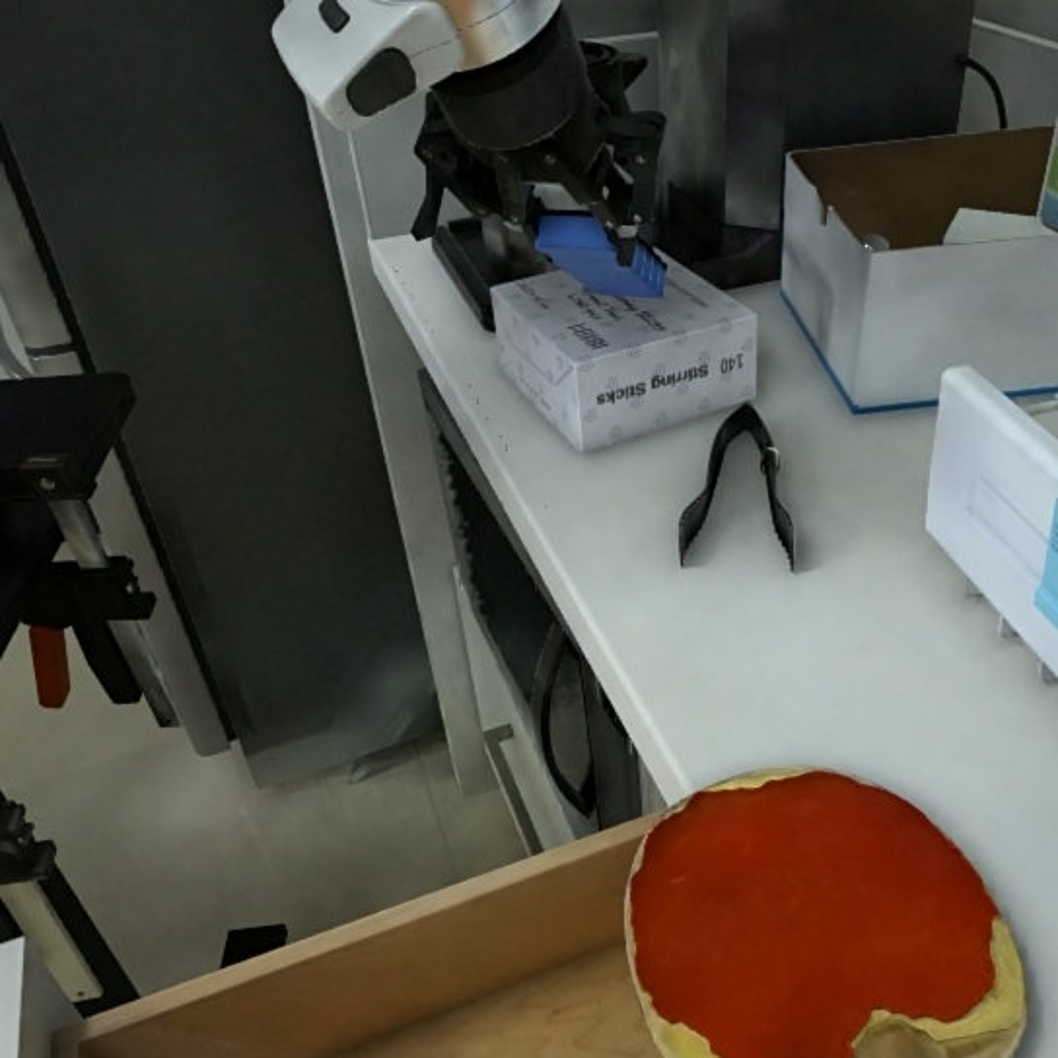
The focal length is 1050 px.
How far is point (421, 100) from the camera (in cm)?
97.6
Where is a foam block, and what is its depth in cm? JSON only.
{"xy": [580, 230], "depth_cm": 61.0}
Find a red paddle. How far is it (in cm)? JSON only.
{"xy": [846, 994], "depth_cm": 39.2}
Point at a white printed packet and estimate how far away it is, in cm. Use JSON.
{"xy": [594, 362], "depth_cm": 68.2}
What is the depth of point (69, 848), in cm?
151.6
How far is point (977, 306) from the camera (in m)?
0.708
